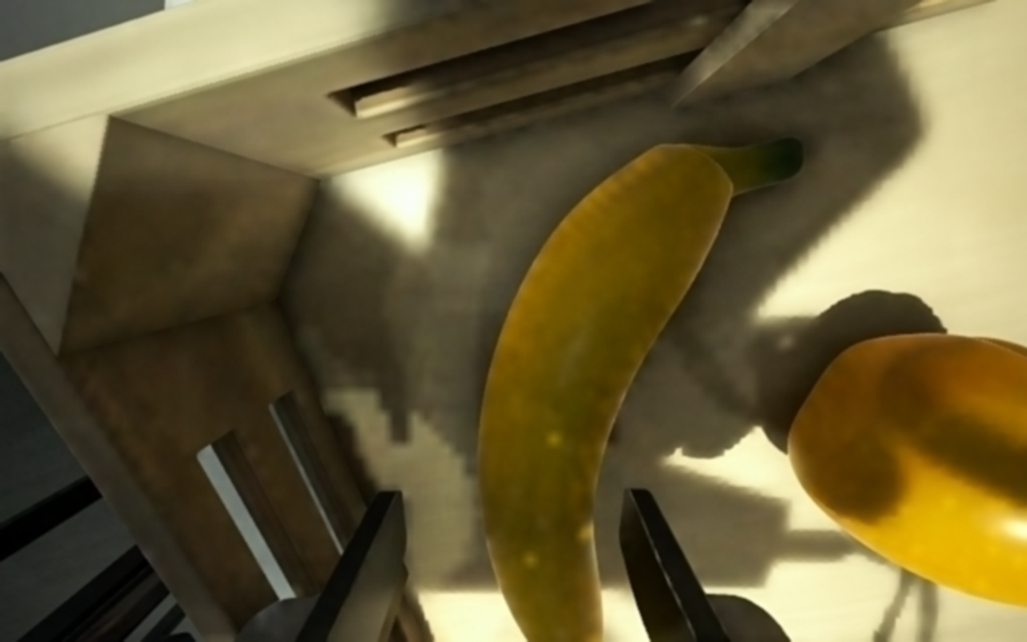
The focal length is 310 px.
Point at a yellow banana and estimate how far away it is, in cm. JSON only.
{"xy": [611, 300], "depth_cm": 6.0}
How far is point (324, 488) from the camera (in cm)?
10.5
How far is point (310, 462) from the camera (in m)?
0.10
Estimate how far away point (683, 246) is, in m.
0.06
